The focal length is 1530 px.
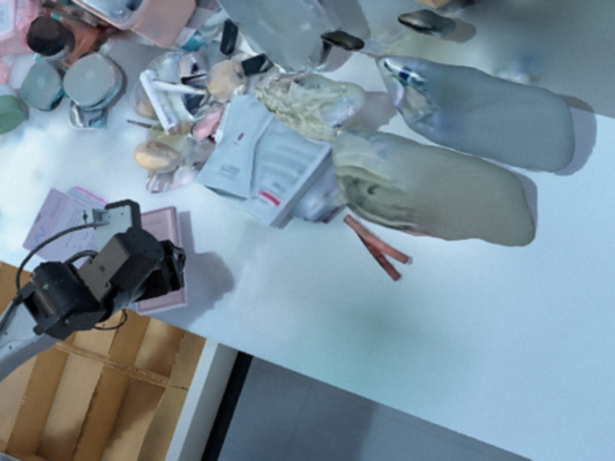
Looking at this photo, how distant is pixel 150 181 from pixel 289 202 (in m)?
0.24

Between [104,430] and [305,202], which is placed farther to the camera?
[104,430]

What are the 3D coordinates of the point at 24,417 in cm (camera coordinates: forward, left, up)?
(229.4, 42.4, -28.1)

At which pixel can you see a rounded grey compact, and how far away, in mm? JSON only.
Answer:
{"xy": [35, 87], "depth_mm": 2250}

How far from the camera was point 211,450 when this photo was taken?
2193mm

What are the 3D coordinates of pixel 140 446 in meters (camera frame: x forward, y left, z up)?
(2.281, 0.249, -0.322)

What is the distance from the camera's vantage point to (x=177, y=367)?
220.5 centimetres

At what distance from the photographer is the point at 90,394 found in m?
2.33

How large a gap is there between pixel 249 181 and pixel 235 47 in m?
0.21

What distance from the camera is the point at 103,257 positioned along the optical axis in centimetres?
186.6

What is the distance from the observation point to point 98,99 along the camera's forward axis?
2.18 meters

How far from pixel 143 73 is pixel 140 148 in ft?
0.37

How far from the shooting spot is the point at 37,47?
2.20 m

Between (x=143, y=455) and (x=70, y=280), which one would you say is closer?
(x=70, y=280)

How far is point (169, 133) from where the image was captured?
2144 millimetres

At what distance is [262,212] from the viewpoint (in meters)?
2.06

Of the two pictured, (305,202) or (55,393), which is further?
(55,393)

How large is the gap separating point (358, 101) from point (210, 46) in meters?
0.31
